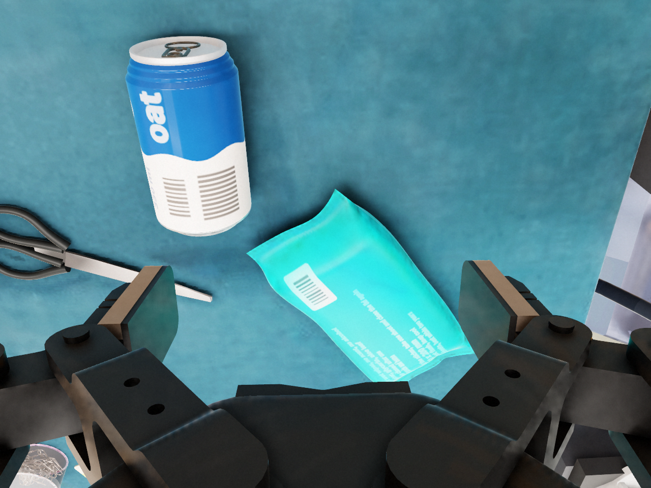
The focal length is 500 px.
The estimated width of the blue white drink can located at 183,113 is 63 millimetres.
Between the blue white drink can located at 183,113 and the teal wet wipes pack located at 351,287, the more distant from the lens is the teal wet wipes pack.
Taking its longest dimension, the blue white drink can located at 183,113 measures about 123 millimetres.
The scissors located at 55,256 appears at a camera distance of 400 millimetres.
